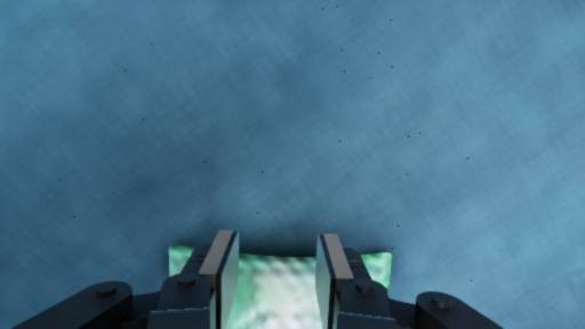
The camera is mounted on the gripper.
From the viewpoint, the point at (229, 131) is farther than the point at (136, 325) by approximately 7.0 centimetres.
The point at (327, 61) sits 16.4 centimetres from the camera.
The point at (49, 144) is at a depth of 17.3 centimetres.
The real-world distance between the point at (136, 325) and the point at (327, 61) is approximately 11.3 centimetres.
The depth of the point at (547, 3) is 15.9 centimetres.
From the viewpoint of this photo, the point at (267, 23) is 16.0 centimetres away.
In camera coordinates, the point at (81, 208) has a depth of 18.0 centimetres.
